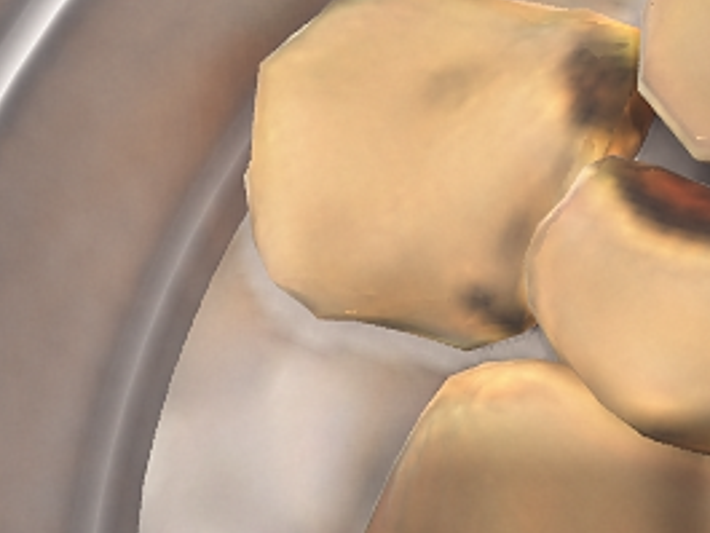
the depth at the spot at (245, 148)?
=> 15.7 centimetres
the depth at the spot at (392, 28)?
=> 14.8 centimetres
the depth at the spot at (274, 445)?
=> 14.6 centimetres
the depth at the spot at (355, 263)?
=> 14.0 centimetres
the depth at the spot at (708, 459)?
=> 11.8 centimetres
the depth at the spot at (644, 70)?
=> 12.8 centimetres
